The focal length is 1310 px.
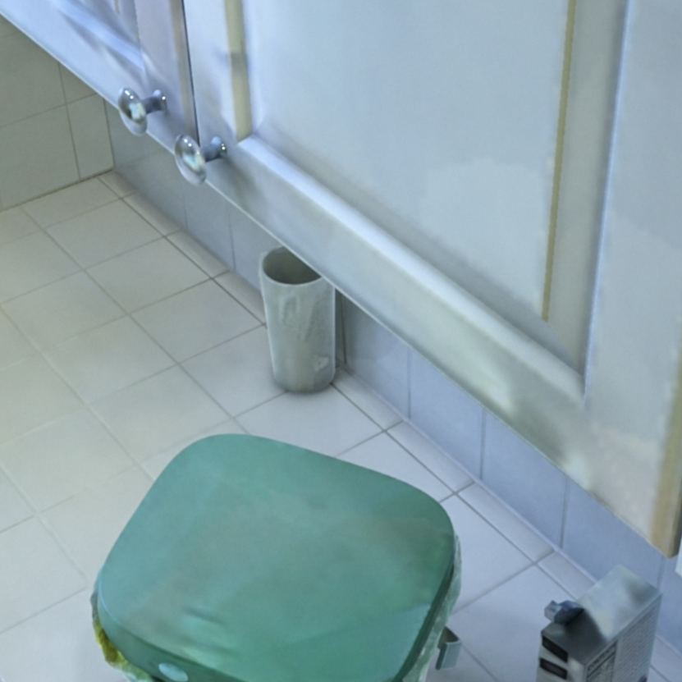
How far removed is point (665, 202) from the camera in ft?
1.568

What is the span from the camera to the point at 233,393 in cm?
139.7

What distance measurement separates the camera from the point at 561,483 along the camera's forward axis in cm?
116.5

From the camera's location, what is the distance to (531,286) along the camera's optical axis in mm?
568

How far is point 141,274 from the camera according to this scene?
1570 millimetres

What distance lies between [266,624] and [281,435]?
0.477m

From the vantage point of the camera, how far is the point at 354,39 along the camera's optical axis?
0.605 m

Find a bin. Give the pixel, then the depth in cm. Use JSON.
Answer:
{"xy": [228, 643], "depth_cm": 87.4}

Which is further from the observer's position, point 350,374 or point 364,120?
point 350,374

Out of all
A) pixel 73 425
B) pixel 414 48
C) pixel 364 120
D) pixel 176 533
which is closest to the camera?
pixel 414 48

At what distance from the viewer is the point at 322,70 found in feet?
2.098

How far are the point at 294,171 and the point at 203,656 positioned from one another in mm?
345

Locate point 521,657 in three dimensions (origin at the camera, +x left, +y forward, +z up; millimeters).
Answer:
(-154, 1122, -270)

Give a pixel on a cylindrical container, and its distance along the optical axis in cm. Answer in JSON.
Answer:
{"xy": [309, 308], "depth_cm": 131.7}

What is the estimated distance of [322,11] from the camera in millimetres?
618

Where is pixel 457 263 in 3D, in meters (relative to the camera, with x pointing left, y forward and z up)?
(-0.055, 0.616, 0.036)

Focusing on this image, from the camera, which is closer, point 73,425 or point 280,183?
point 280,183

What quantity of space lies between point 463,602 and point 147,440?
1.238 ft

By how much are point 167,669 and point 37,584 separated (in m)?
0.356
